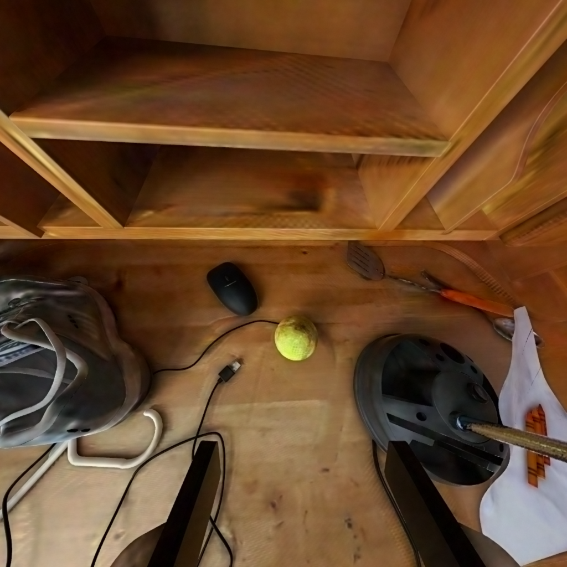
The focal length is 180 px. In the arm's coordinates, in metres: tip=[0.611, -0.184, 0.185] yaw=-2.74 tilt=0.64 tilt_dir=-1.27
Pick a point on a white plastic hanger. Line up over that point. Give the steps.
White plastic hanger: pixel (123, 463)
Spot straight below the gripper: (281, 389)
Gap right in the picture ≈ -0.187 m
Gap up in the picture ≈ -0.073 m
Picture right, in the arm's axes = (cos(yaw), sin(yaw)) = (cos(-2.74), sin(-2.74)) = (-0.920, -0.391)
Picture up, in the arm's axes = (-sin(yaw), cos(yaw)) = (0.391, -0.920)
Move = gap right × picture right + gap up × picture up = -0.187 × (-0.920, -0.391) + (-0.073) × (0.391, -0.920) = (0.143, 0.140) m
New position = tip + move = (0.611, -0.184) + (0.143, 0.140) = (0.754, -0.044) m
Distance to move = √(0.143² + 0.140²) = 0.200 m
Lined up already (within 0.02 m)? 0.200 ≥ 0.02, so no
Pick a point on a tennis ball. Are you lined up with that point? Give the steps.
Tennis ball: pixel (297, 333)
Spot straight below the gripper: (281, 389)
Gap right in the picture ≈ 0.018 m
Gap up in the picture ≈ 0.070 m
Picture right, in the arm's axes = (cos(yaw), sin(yaw)) = (cos(-2.74), sin(-2.74)) = (-0.920, -0.391)
Picture up, in the arm's axes = (-sin(yaw), cos(yaw)) = (0.391, -0.920)
Move = gap right × picture right + gap up × picture up = 0.018 × (-0.920, -0.391) + 0.070 × (0.391, -0.920) = (0.011, -0.071) m
New position = tip + move = (0.611, -0.184) + (0.011, -0.071) = (0.622, -0.255) m
Distance to move = √(0.011² + (-0.071)²) = 0.072 m
Lined up (within 0.02 m)? 0.072 ≥ 0.02, so no
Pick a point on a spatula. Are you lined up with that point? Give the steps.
Spatula: pixel (467, 298)
Spot straight below the gripper: (281, 389)
Gap right in the picture ≈ 0.338 m
Gap up in the picture ≈ 0.140 m
Picture right, in the arm's axes = (cos(yaw), sin(yaw)) = (cos(-2.74), sin(-2.74)) = (-0.920, -0.391)
Picture up, in the arm's axes = (-sin(yaw), cos(yaw)) = (0.391, -0.920)
Move = gap right × picture right + gap up × picture up = 0.338 × (-0.920, -0.391) + 0.140 × (0.391, -0.920) = (-0.256, -0.261) m
New position = tip + move = (0.611, -0.184) + (-0.256, -0.261) = (0.355, -0.445) m
Distance to move = √((-0.256)² + (-0.261)²) = 0.366 m
Lined up (within 0.02 m)? 0.366 ≥ 0.02, so no
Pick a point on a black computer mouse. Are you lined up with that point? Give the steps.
Black computer mouse: pixel (221, 278)
Spot straight below the gripper: (281, 389)
Gap right in the picture ≈ -0.103 m
Gap up in the picture ≈ 0.165 m
Picture right, in the arm's axes = (cos(yaw), sin(yaw)) = (cos(-2.74), sin(-2.74)) = (-0.920, -0.391)
Picture up, in the arm's axes = (-sin(yaw), cos(yaw)) = (0.391, -0.920)
Move = gap right × picture right + gap up × picture up = -0.103 × (-0.920, -0.391) + 0.165 × (0.391, -0.920) = (0.159, -0.112) m
New position = tip + move = (0.611, -0.184) + (0.159, -0.112) = (0.770, -0.296) m
Distance to move = √(0.159² + (-0.112)²) = 0.194 m
Lined up (within 0.02 m)? 0.194 ≥ 0.02, so no
